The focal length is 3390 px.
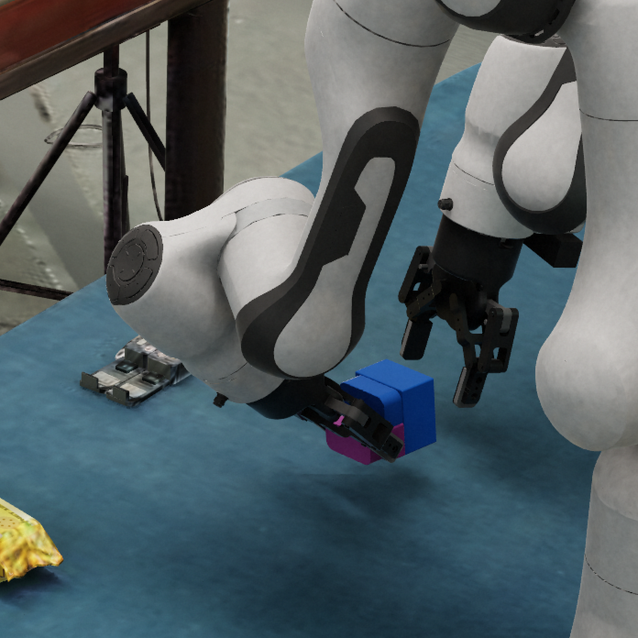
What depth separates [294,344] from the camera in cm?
266.2

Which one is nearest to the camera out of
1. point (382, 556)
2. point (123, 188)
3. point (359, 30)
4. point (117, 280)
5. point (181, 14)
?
point (359, 30)

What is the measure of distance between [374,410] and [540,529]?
0.588 ft

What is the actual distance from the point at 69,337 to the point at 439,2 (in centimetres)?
85.2

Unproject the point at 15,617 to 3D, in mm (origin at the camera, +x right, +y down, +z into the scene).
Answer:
(-252, 247, 2809)

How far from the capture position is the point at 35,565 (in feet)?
9.30

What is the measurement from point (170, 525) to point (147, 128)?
1.55 meters

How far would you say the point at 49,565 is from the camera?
2839 millimetres

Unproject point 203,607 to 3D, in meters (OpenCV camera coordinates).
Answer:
(-0.096, 0.241, 2.833)

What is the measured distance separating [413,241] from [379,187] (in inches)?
31.04

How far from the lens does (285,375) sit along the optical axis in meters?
2.69

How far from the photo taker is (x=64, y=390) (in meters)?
3.12

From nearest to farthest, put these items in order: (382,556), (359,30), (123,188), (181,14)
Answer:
(359,30) → (382,556) → (181,14) → (123,188)

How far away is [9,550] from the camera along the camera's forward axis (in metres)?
2.83

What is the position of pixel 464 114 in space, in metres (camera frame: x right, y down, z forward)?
(0.156, -0.220, 3.642)

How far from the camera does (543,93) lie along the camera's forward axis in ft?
9.20

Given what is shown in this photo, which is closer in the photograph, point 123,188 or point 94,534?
point 94,534

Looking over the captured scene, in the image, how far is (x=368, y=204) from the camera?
102.86 inches

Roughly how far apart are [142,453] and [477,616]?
373 millimetres

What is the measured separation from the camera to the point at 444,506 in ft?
9.78

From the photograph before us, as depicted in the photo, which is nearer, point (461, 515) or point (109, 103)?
point (461, 515)

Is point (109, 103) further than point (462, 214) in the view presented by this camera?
Yes

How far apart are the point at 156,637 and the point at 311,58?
0.51 meters
